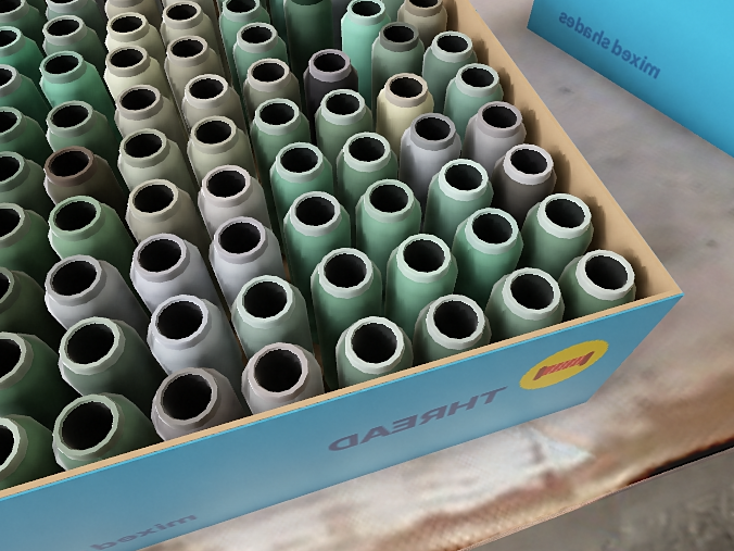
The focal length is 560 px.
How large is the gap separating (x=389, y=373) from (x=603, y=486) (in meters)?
0.09

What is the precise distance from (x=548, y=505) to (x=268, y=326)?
3.80 inches

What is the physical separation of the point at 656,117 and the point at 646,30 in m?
0.04

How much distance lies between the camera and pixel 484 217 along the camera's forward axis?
13.5 centimetres

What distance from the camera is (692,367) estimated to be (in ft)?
0.58

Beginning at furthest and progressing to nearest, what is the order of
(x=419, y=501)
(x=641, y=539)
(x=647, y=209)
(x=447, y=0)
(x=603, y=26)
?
1. (x=641, y=539)
2. (x=603, y=26)
3. (x=647, y=209)
4. (x=447, y=0)
5. (x=419, y=501)

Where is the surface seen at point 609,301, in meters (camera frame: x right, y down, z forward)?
(0.053, 0.006, 0.122)

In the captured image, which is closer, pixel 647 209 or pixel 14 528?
pixel 14 528

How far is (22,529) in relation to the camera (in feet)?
0.36

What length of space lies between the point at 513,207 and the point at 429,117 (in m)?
0.03

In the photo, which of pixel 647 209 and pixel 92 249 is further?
pixel 647 209

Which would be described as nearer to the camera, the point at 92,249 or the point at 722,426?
the point at 92,249

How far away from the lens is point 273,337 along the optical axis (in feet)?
0.39

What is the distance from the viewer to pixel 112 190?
0.15 metres

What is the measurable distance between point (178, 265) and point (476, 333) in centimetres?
6.6

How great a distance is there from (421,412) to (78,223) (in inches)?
3.78

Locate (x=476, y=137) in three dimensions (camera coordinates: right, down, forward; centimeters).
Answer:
(3.0, -3.7, 15.3)

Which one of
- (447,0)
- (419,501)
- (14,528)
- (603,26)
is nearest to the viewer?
(14,528)

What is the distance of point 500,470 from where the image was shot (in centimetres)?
16.0

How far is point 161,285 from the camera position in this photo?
12.4cm

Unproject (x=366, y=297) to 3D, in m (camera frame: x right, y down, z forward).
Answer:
(0.000, 0.005, 0.124)

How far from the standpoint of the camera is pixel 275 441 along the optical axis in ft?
0.37

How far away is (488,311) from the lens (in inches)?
5.04
